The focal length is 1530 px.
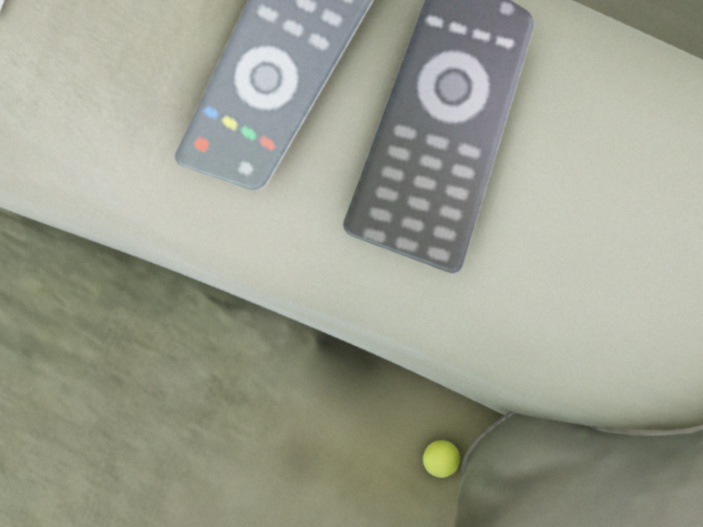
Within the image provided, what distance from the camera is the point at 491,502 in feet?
3.80

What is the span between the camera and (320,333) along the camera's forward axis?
129.4 cm

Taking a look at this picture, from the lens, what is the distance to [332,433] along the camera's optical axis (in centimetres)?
128.5

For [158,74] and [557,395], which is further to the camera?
[557,395]

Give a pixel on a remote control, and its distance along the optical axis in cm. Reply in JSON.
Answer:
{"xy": [430, 222], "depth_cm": 99.1}

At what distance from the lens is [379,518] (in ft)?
4.22

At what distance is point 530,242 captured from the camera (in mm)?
1017

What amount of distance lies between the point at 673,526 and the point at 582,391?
0.406ft

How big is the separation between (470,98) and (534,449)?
312 mm

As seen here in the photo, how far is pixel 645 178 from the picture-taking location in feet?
3.31

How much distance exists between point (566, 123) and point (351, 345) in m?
0.36

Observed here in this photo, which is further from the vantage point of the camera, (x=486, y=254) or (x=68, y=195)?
(x=68, y=195)

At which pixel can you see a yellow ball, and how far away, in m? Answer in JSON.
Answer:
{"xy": [439, 463], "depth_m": 1.265}

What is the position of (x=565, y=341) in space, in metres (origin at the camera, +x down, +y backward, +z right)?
(0.054, -1.050, 0.146)

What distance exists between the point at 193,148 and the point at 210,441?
36.4 centimetres

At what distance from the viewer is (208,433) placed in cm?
127.7

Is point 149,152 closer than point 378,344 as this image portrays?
Yes

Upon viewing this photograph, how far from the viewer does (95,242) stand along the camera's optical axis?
4.211 ft

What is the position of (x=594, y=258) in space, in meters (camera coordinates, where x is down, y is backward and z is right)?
(-0.004, -1.016, 0.161)
